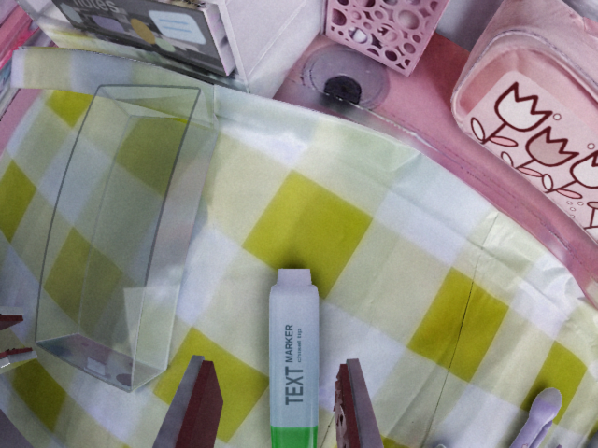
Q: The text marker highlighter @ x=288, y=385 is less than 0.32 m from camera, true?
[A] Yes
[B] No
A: [A]
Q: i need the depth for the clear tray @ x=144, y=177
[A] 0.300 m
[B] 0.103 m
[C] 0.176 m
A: [C]
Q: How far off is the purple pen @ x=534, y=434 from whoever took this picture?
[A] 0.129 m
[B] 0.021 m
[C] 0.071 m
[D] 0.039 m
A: [A]
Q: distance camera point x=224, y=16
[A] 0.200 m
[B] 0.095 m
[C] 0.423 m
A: [B]
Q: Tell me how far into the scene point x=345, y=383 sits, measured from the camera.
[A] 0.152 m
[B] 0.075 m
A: [B]
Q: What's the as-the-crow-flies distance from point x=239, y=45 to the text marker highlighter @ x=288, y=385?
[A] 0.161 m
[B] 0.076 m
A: [A]
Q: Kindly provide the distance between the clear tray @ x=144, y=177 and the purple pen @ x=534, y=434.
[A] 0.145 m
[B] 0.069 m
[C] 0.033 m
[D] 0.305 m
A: [D]
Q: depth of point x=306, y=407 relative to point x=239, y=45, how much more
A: 0.027 m
